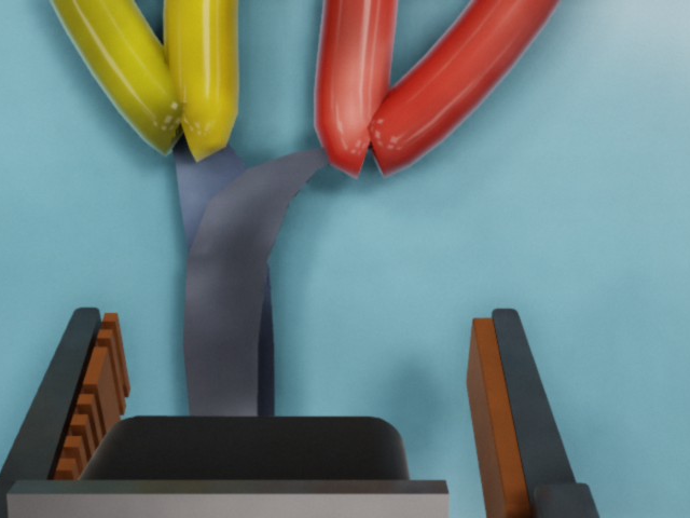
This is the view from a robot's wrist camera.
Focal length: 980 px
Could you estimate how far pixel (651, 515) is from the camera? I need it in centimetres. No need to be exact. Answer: 18 cm
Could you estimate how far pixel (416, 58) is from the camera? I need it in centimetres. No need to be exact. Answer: 18 cm
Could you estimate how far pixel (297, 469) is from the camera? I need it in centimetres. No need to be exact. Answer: 7 cm
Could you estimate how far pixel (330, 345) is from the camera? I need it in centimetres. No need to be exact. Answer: 18 cm
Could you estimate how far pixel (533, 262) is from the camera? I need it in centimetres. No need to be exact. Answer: 18 cm
